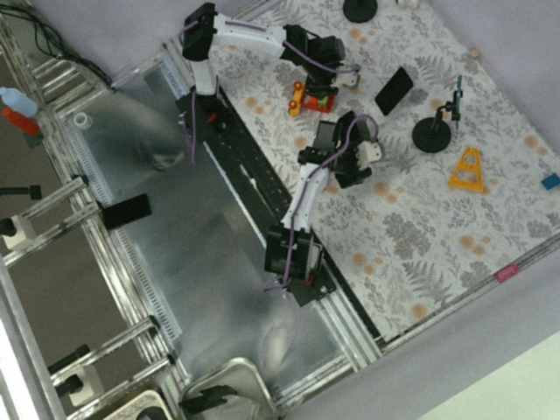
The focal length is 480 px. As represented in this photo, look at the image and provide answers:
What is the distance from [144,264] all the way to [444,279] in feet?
2.905

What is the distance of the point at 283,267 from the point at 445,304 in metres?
0.614

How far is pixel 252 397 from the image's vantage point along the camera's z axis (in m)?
1.339

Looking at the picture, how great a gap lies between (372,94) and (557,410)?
1451mm

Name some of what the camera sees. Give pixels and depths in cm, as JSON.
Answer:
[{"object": "black phone holder", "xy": [428, 130], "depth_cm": 144.1}]

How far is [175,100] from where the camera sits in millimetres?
1613

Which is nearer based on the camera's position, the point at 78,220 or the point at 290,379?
the point at 290,379

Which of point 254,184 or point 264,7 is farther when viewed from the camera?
point 264,7

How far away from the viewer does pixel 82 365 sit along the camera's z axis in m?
1.402

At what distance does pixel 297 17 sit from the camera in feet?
5.330

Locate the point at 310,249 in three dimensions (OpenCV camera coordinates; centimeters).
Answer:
(6.2, 8.2, 99.4)

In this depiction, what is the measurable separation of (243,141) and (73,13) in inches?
23.96

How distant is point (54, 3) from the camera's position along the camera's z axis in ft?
4.366

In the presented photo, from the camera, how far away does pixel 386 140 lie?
147.4 cm

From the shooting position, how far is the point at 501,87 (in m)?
1.478

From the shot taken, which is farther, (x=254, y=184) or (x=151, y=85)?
(x=151, y=85)

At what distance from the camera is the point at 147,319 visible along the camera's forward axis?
1.408 metres

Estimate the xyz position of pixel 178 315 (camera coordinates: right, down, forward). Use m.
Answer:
(-0.299, 0.311, 1.430)
